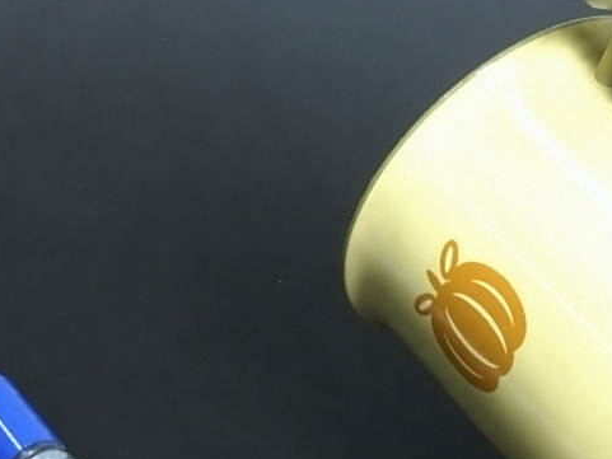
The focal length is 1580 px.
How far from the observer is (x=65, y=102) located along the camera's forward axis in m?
0.609

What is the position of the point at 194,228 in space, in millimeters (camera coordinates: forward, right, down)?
(526, -37, 0)

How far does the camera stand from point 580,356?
317 millimetres

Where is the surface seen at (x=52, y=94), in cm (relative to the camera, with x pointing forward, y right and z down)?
(61.5, -9.9, -5.3)

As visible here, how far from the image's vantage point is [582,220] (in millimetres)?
323

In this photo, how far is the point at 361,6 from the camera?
2.413ft

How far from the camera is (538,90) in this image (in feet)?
1.115

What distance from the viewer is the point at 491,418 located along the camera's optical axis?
13.42 inches

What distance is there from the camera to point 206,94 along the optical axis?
62.8cm

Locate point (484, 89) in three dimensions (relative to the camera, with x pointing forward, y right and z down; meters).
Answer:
(0.341, 0.038, -0.030)

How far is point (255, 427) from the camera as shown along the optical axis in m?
0.426

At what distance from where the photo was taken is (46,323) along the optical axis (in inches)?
18.27
